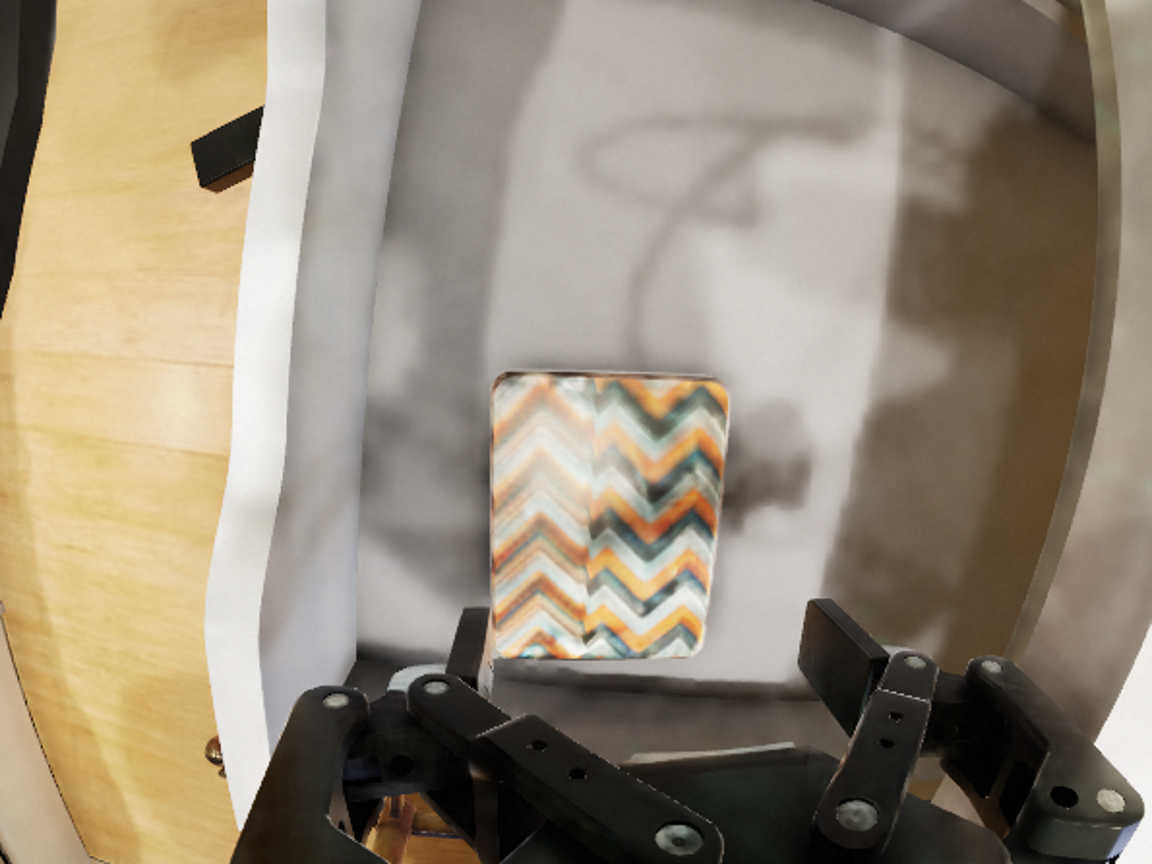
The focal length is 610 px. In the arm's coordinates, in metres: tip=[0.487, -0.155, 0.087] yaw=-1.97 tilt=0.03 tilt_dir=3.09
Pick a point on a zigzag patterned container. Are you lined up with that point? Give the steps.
Zigzag patterned container: at (622, 533)
Going straight down, the gripper lands at: (625, 559)
Gap right in the picture ≈ -0.002 m
Gap up in the picture ≈ 0.009 m
Picture right, in the arm's axes = (cos(yaw), sin(yaw)) = (cos(-1.97), sin(-1.97)) = (-0.389, -0.921)
Picture up, in the arm's axes = (-sin(yaw), cos(yaw)) = (0.921, -0.389)
Move = gap right * picture right + gap up * picture up = -0.002 * (-0.389, -0.921) + 0.009 * (0.921, -0.389) = (0.009, -0.002) m
Target = tip + move = (0.487, -0.155) + (0.009, -0.002) = (0.496, -0.157) m
Distance to move = sqrt(0.009^2 + (-0.002)^2) = 0.009 m
Lined up (within 0.02 m)? 0.009 < 0.02, so yes
